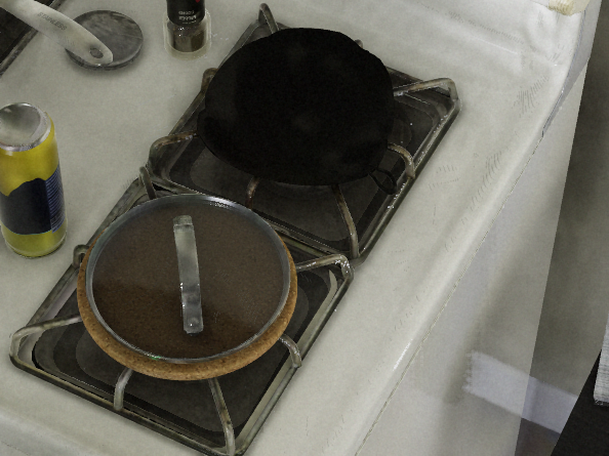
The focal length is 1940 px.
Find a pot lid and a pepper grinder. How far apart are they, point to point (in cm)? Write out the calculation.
Pot lid: at (162, 305), depth ≈ 156.8 cm
Pepper grinder: at (189, 32), depth ≈ 178.5 cm
Gap across the image ≈ 24.1 cm
Depth gap = 178.5 − 156.8 = 21.7 cm
Distance = √(gap across the image² + depth gap²) = √(24.1² + 21.7²) = 32.4 cm
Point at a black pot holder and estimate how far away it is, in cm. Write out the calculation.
Location: (266, 120)
Opposite edges: (205, 96), (394, 115)
Size in pixels = √((394 − 205)² + (115 − 96)²) = 190 px
True size ≈ 16.9 cm
Depth = focal length × true size ÷ size in pixels = 1940 × 16.9 ÷ 190 = 172.6 cm
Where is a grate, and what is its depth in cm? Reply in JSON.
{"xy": [451, 85], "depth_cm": 177.0}
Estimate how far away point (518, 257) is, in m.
1.944
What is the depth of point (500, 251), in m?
1.839
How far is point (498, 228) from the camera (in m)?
1.782
